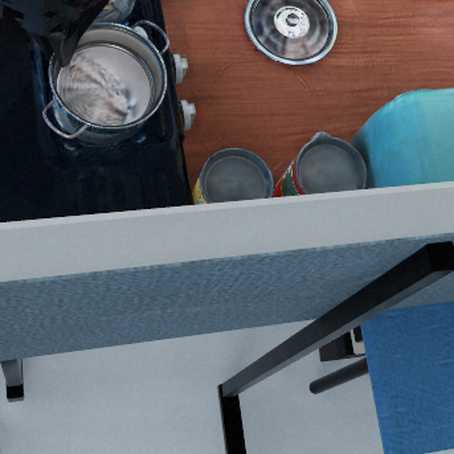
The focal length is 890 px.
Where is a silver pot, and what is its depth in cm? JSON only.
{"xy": [103, 95], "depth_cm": 76.9}
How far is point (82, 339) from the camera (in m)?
0.804
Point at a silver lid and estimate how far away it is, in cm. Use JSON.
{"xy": [270, 24], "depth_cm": 90.4}
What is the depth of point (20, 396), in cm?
132.0
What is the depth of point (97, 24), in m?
0.759
